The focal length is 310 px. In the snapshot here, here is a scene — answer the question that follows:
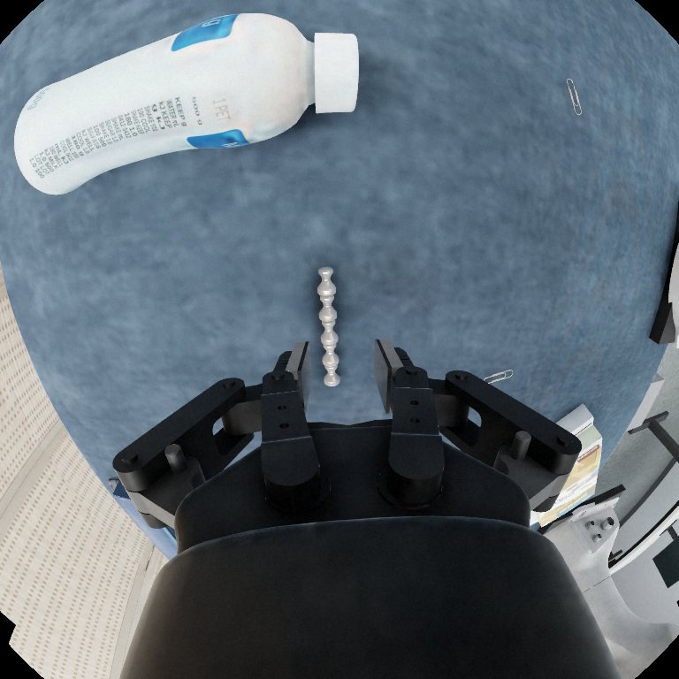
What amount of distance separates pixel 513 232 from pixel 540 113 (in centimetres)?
8.8

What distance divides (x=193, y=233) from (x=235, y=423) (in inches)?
4.77

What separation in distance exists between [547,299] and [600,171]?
11.2cm

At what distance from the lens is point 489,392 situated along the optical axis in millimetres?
98

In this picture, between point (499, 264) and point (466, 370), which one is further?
point (466, 370)

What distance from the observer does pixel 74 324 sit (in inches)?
7.33

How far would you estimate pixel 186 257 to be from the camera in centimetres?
17.2

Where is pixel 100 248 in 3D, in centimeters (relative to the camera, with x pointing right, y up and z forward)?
(-16.4, 6.2, 16.2)

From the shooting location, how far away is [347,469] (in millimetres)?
70

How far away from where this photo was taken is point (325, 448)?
0.254 feet

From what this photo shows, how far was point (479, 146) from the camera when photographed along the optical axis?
0.483 ft

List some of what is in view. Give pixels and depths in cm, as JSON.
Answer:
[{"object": "white bottle", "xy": [197, 86], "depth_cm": 7.7}]

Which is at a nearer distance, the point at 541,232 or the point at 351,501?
the point at 351,501

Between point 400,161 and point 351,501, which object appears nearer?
point 351,501

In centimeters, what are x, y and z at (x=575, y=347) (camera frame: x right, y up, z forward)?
(20.7, -0.7, 21.7)

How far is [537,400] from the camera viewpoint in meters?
0.242

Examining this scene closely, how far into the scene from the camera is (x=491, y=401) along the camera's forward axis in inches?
3.63

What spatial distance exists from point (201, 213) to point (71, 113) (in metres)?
0.098
